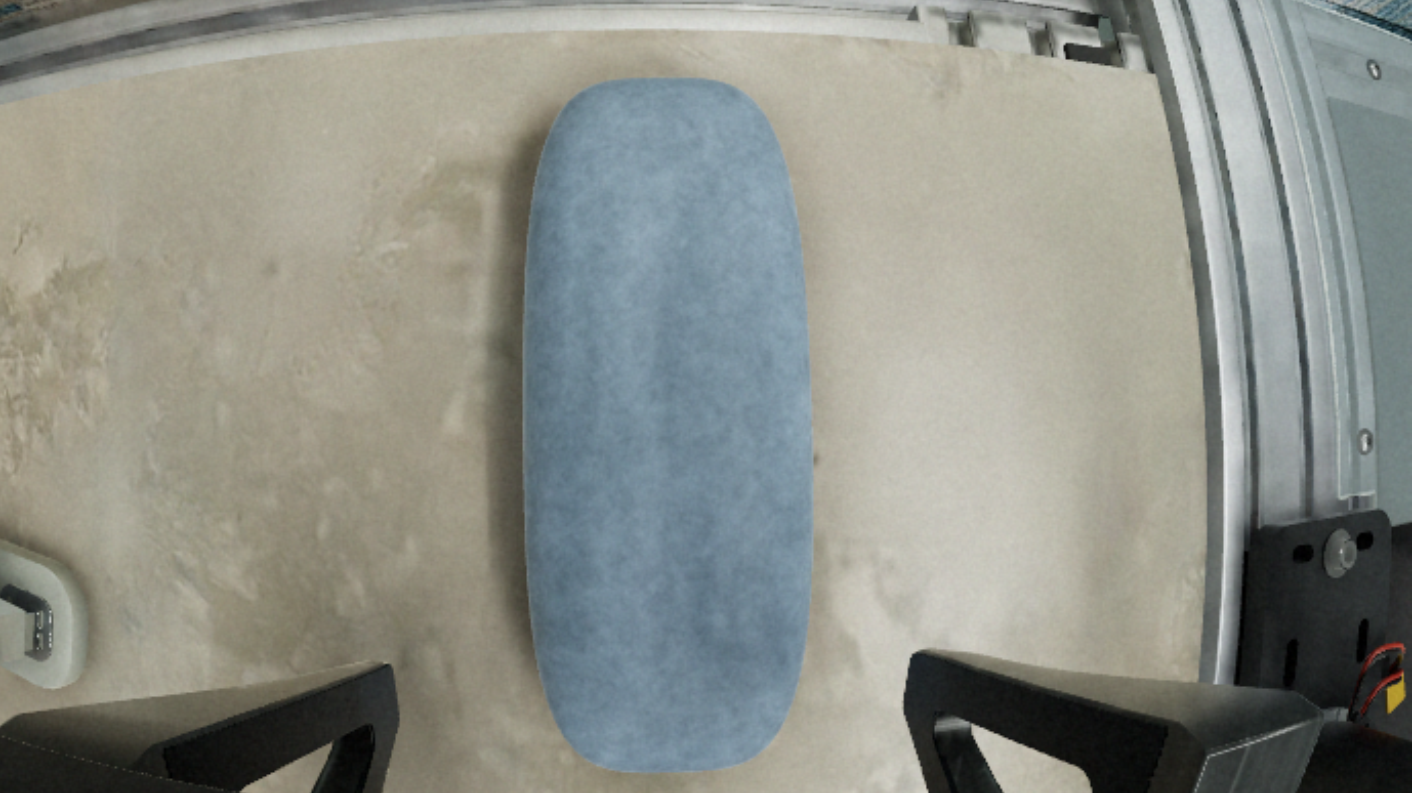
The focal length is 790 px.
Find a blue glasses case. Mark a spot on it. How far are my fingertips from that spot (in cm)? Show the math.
Where the fingertips would meet: at (653, 695), depth ≈ 12.8 cm
Blue glasses case: at (701, 275), depth ≈ 16.3 cm
Ahead = object depth − fingertip depth = 16.3 − 12.8 = 3.5 cm
Right of the fingertips ≈ 1.1 cm
Down from the fingertips ≈ -7.5 cm
Total distance = √(ahead² + right² + down²) = √(3.5² + 1.1² + (-7.5)²) = 8.3 cm
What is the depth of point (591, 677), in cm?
15.7
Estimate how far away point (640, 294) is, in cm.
16.2
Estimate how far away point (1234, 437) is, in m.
0.197
